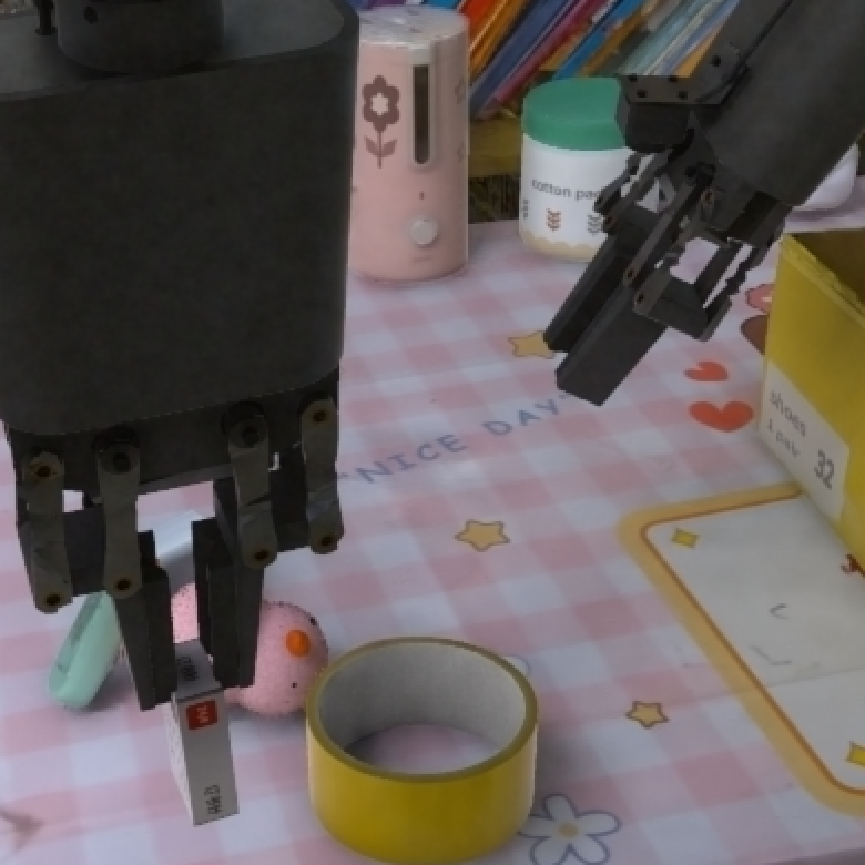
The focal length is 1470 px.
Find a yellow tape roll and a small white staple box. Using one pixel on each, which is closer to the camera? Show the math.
Yellow tape roll: pixel (358, 804), depth ≈ 54.1 cm
Small white staple box: pixel (200, 713), depth ≈ 45.4 cm
Compare the depths: 45.4 < 54.1
Closer to the camera: small white staple box
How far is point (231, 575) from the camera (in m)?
0.43
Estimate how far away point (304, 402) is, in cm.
38.9
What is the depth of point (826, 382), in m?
0.69
